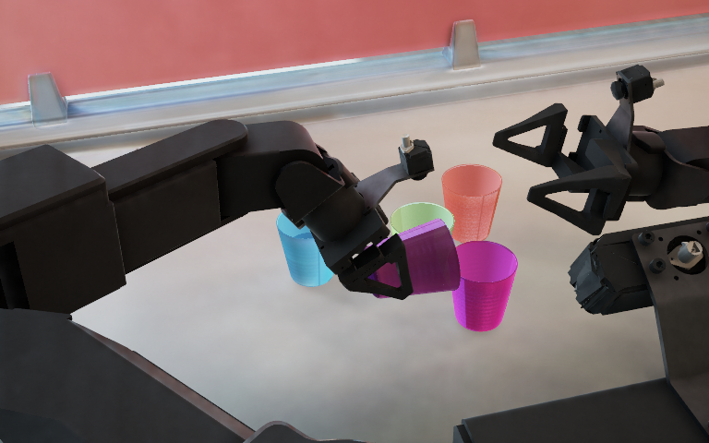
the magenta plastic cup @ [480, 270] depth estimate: 94.9 cm
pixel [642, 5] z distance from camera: 143.1 cm
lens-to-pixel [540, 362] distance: 89.1 cm
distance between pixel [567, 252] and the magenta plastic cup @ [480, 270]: 15.8 cm
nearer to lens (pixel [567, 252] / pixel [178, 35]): Pixel [567, 252]
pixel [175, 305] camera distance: 98.5 cm
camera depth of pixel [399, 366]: 89.2 cm
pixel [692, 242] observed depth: 40.3 cm
